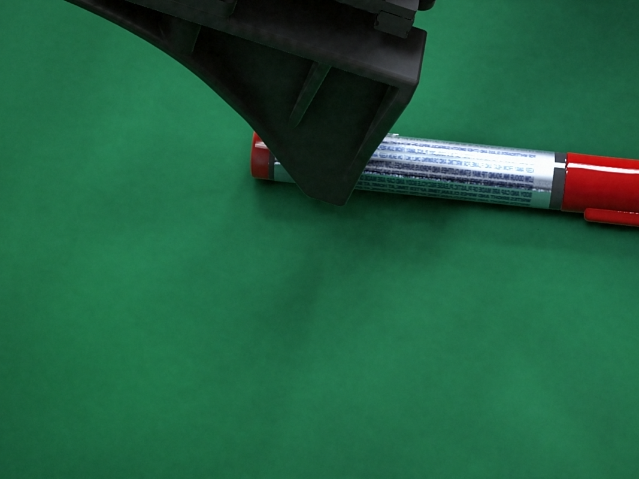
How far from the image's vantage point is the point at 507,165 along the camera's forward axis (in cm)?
62.5

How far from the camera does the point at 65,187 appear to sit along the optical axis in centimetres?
63.7

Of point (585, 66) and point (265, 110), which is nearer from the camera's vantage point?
point (265, 110)

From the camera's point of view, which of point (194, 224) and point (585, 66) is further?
point (585, 66)

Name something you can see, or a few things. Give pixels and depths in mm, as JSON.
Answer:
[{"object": "red marker cap", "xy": [611, 186], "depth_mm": 622}]

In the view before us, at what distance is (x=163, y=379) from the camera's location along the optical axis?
0.590 meters

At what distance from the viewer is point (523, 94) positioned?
668 millimetres

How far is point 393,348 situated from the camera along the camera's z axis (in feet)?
1.965

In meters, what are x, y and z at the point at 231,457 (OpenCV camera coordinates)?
(-0.024, 0.059, 0.572)

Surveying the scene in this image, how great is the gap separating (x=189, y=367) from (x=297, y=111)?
3.05 inches

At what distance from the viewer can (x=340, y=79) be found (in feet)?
1.889

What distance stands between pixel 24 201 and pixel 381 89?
12.2 cm

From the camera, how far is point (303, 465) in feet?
1.874

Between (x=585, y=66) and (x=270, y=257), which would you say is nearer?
(x=270, y=257)

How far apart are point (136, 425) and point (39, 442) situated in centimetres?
2.7

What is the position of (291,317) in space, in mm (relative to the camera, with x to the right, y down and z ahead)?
(-8, 22, 606)

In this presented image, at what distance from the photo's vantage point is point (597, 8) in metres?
0.696

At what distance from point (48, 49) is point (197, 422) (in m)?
0.156
